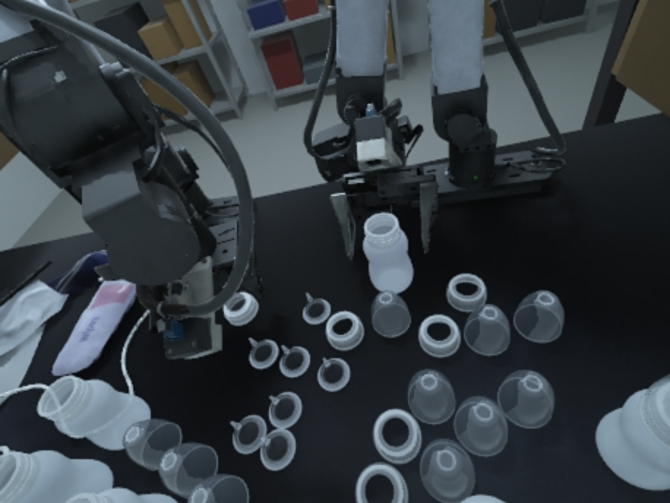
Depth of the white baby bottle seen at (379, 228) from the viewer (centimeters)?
40 cm

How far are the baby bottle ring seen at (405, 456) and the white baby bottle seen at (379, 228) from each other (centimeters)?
23 cm

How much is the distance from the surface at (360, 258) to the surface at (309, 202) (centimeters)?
17 cm

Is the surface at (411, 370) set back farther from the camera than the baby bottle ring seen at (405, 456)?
Yes

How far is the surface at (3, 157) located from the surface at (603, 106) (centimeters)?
115 cm

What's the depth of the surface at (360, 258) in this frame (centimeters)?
47 cm

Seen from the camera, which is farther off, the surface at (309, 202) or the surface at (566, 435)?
The surface at (309, 202)

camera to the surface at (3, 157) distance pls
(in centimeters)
64 cm

